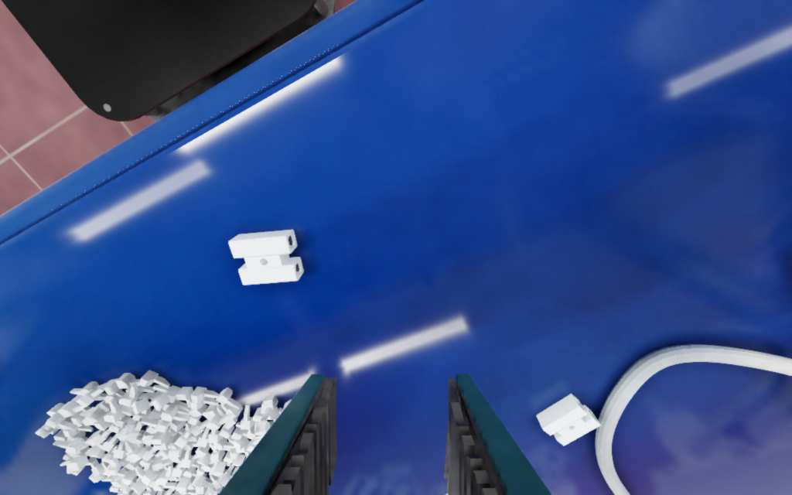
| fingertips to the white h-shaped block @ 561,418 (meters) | 0.077 to the right, 0.031 down, 0.050 forward |
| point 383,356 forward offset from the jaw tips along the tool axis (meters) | 0.047 |
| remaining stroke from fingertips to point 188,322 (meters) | 0.041 |
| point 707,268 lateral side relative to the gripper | right |
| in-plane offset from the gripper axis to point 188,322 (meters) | 0.085 to the left, 0.015 up |
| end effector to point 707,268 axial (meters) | 0.030 |
